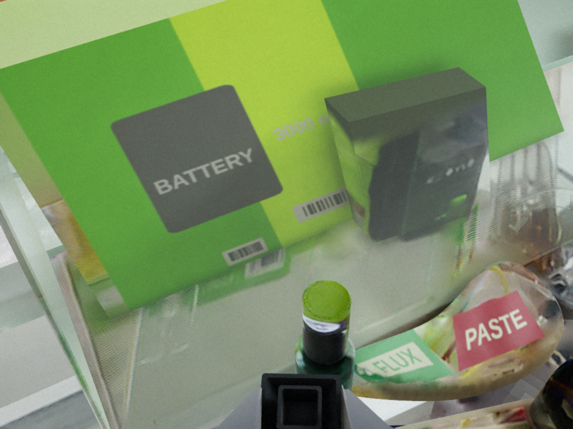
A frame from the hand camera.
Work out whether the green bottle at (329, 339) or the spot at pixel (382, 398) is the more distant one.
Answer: the spot at pixel (382, 398)
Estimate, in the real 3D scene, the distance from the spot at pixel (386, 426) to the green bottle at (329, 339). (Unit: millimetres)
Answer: 186 mm
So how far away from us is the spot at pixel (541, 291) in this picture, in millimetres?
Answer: 423 mm
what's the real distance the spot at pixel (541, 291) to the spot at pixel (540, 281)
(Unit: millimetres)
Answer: 8 mm
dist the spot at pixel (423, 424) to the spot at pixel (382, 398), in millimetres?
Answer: 59 mm
